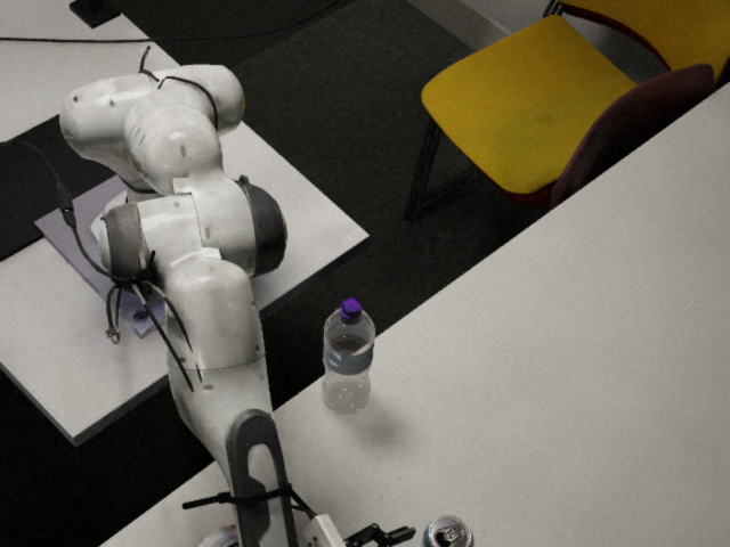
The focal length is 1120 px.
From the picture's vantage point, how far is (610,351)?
5.911 ft

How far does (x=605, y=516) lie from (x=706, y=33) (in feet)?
3.798

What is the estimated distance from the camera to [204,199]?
4.228ft

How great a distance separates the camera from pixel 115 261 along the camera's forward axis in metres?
1.254

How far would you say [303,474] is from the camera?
164.2cm

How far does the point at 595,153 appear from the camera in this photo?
82.19 inches

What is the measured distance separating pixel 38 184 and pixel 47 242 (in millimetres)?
125

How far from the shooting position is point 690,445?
1.703 m

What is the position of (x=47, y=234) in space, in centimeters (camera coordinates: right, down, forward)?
(-52.8, -6.5, 185.5)

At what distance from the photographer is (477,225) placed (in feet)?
9.577

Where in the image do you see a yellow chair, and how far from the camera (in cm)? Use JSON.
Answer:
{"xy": [556, 90], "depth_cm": 255.0}

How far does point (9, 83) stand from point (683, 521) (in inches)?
55.71

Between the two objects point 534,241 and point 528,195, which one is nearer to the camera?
point 534,241

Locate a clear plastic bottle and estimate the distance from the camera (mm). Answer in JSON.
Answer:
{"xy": [341, 391], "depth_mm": 1652}

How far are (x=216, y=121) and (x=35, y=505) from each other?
1.230m

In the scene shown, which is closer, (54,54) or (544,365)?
(544,365)

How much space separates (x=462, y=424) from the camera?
1706 mm

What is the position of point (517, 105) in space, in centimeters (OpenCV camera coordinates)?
(34.1, -37.6, 249.9)
